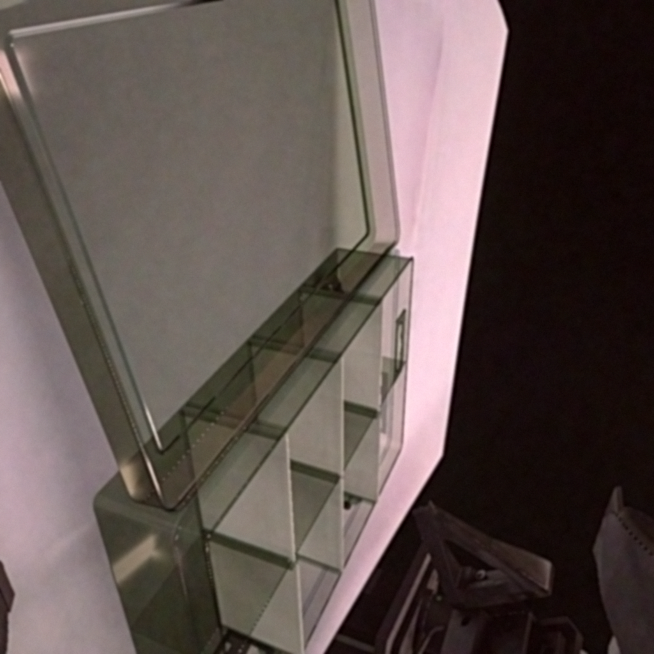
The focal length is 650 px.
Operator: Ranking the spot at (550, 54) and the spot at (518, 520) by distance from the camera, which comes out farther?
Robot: That would be the spot at (518, 520).
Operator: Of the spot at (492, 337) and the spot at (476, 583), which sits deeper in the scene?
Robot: The spot at (492, 337) is farther.
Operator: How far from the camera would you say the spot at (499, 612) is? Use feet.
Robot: The camera is 1.2ft from the spot at (499, 612).
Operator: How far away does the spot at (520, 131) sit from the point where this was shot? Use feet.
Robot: Depth: 4.4ft.
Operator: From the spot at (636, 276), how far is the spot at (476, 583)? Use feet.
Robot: I'd say 3.9ft.
